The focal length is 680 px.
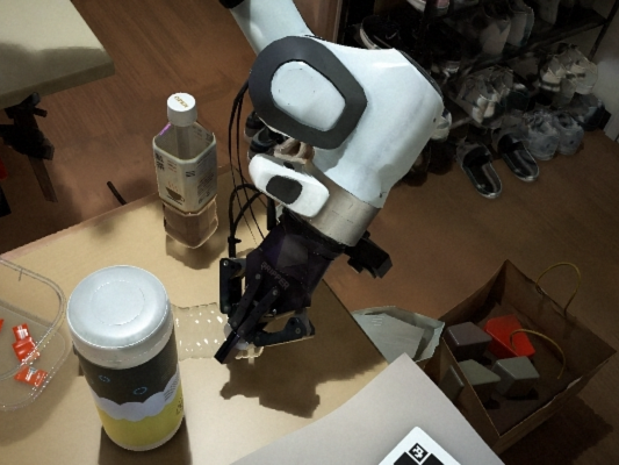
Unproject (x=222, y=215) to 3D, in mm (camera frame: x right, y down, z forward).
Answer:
(-115, -22, 902)

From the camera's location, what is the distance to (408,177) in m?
2.009

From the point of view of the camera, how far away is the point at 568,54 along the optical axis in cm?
206.3

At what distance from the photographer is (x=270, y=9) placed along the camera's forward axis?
71.2 centimetres

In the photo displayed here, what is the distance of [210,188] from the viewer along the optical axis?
0.805 m

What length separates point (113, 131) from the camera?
6.710 ft

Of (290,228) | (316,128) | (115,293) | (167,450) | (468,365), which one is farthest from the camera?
(468,365)

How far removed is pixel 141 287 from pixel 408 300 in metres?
1.265

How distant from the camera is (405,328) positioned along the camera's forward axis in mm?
1363

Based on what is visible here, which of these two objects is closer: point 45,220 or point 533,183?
point 45,220

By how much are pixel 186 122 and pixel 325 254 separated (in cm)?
20.6

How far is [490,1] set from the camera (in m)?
1.607

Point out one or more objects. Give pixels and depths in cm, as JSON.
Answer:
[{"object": "bottle", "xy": [181, 188], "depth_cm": 77.0}, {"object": "grey block", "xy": [519, 373], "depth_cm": 133.1}, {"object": "clear plastic container", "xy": [19, 305], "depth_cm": 78.4}, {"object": "wipes canister", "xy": [137, 364], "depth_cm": 55.9}, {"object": "slide", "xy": [477, 154], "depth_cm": 203.0}]

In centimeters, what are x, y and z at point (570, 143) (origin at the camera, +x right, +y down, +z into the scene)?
(81.6, -27.7, 211.6)

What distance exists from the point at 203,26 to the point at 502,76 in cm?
106.3

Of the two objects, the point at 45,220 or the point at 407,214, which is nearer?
the point at 45,220

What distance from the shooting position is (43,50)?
97.5cm

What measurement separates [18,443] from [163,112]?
1548 millimetres
